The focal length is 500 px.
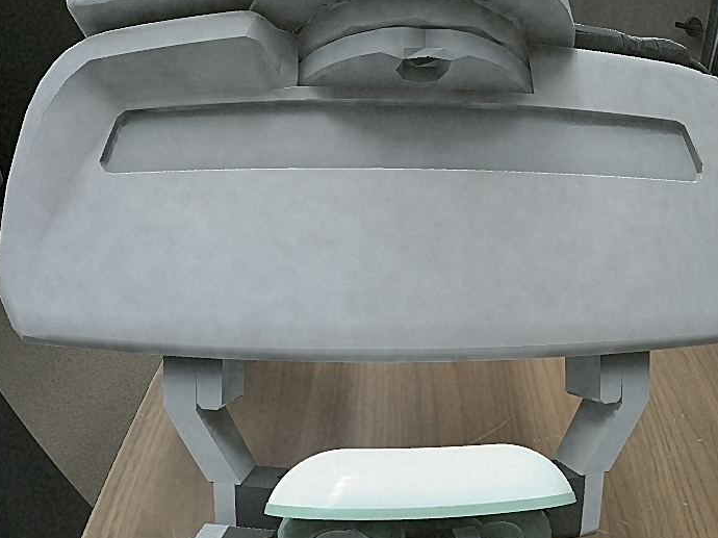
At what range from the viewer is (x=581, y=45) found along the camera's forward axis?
0.388 feet

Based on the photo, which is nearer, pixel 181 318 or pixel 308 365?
pixel 181 318

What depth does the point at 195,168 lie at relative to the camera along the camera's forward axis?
103mm

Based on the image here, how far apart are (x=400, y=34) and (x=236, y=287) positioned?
0.196 feet

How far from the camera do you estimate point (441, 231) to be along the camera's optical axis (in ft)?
0.321

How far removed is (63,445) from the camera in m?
1.181

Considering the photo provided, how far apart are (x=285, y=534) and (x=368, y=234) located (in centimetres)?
6.6

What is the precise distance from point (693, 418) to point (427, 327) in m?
0.296

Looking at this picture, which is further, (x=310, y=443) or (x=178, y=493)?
(x=310, y=443)

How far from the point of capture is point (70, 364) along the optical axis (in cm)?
142.4

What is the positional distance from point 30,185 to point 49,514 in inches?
23.27

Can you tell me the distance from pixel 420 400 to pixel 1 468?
17.86 inches

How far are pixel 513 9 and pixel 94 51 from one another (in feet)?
0.314

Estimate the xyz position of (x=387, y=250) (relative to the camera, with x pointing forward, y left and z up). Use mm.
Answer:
(97, -6, 4)

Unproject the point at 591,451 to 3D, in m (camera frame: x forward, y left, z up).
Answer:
(0.102, -0.054, -0.043)

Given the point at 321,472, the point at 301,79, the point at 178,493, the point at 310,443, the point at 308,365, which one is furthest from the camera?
the point at 308,365

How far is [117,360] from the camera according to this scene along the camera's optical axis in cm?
145.1

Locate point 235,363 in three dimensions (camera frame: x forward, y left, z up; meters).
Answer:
(0.114, 0.029, -0.023)

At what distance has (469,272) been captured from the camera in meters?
0.097

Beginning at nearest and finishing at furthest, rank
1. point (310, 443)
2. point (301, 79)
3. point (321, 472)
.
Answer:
1. point (321, 472)
2. point (301, 79)
3. point (310, 443)

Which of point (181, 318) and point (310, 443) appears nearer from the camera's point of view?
point (181, 318)

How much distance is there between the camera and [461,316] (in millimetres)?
95

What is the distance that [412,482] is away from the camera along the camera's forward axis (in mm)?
80
